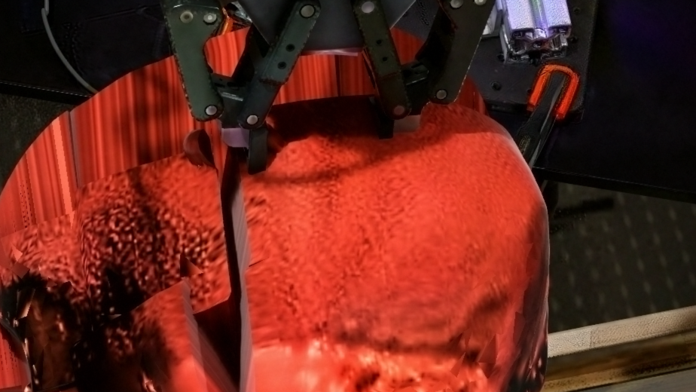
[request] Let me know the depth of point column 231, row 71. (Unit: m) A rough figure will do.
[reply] 1.1
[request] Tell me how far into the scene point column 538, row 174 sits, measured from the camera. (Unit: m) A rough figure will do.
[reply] 1.6
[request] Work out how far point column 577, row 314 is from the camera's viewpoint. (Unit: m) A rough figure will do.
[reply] 2.4
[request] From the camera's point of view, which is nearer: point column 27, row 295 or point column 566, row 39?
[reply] point column 27, row 295
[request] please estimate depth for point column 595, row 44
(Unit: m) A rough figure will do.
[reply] 1.7
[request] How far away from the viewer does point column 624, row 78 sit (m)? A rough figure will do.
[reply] 1.7
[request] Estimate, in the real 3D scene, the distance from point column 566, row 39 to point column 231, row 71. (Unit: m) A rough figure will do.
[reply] 0.6
